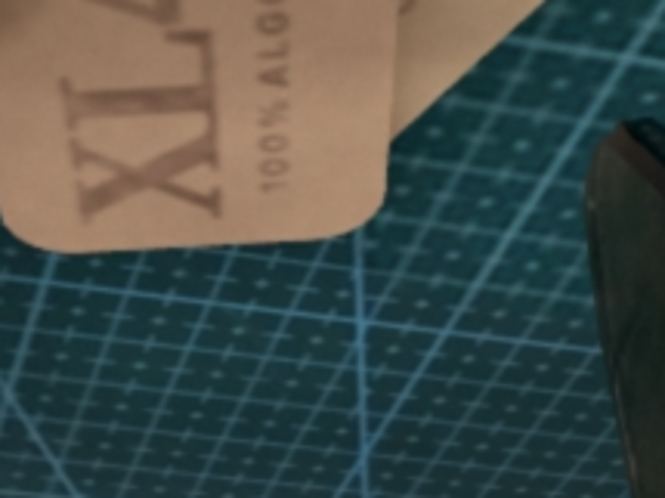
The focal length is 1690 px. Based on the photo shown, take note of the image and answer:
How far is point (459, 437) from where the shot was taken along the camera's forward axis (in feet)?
0.758

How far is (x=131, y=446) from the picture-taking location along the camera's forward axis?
0.743 feet

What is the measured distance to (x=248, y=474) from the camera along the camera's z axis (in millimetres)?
235

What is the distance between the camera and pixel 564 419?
229mm

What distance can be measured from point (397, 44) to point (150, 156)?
0.027 m

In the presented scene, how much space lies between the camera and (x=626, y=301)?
5.54 inches

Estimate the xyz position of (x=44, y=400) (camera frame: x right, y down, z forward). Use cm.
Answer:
(-3.7, 1.9, 21.6)

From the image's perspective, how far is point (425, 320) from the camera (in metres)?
0.208

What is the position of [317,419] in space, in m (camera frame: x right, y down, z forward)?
(-0.002, 0.022, 0.224)

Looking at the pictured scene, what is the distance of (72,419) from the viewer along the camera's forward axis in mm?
220

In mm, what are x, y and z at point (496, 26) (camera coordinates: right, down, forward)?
(15, -21, 161)

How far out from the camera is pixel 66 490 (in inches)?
9.23

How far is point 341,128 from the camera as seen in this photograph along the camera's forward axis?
0.167 metres
